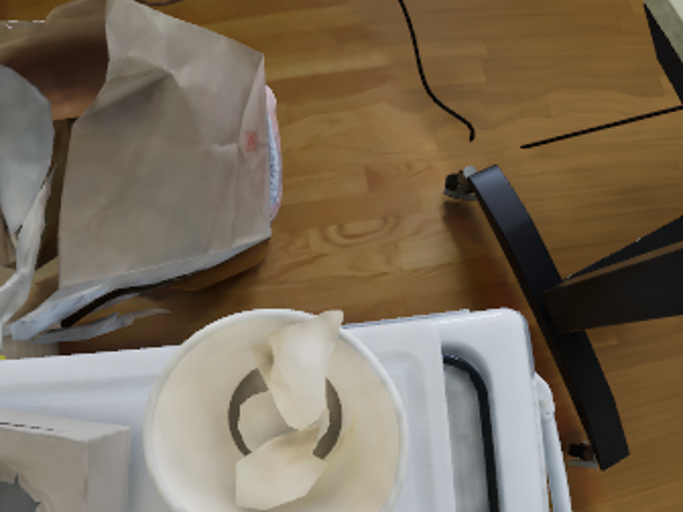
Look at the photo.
need distance the burner grate at (492, 488) to the white paper at (15, 139) -> 46.8 cm
How far from the surface at (27, 476) is the surface at (122, 55)? -> 29.3 cm
What's the z-distance of the burner grate at (492, 488) from the camera? -> 35.7 cm
Which of the surface at (671, 391) and the white paper at (15, 139) is at the front, depth-wise? -> the white paper at (15, 139)
What is the direct line distance between the surface at (608, 167) and the surface at (147, 55)? -> 123.4 cm
Determine whether the surface at (27, 476) is positioned farther from the camera than the surface at (653, 214). -> no
the surface at (122, 55) or the surface at (655, 141) nearer to camera -> the surface at (122, 55)
